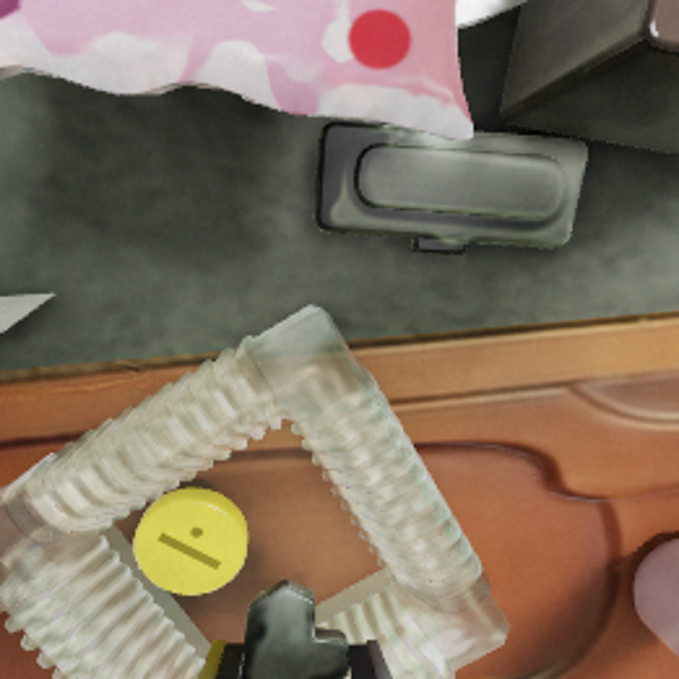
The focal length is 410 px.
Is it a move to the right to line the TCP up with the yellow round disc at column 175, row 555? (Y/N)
N
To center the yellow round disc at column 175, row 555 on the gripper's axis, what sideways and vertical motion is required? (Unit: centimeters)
Move the gripper 5.0 cm to the left and 3.6 cm up.
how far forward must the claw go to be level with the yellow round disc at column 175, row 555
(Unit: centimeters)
Around 1.1 cm to go.
